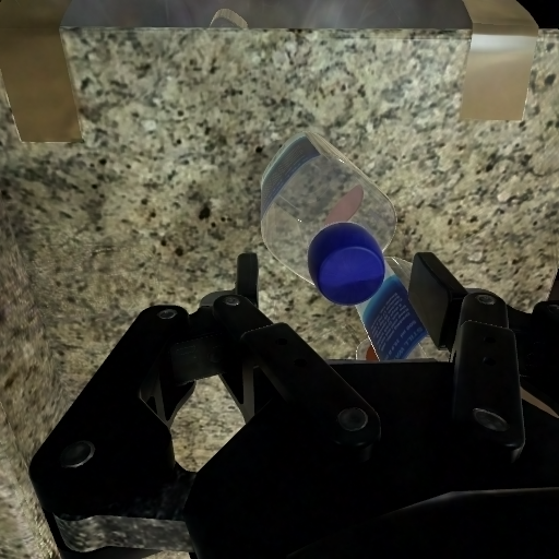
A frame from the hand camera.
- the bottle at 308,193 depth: 185 millimetres.
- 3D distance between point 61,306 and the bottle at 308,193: 284 millimetres.
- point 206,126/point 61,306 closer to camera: Point 206,126.
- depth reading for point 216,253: 349 millimetres.
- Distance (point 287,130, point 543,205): 227 millimetres.
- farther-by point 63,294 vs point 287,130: 53 millimetres.
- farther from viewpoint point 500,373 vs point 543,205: Point 543,205.
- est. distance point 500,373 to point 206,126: 275 millimetres.
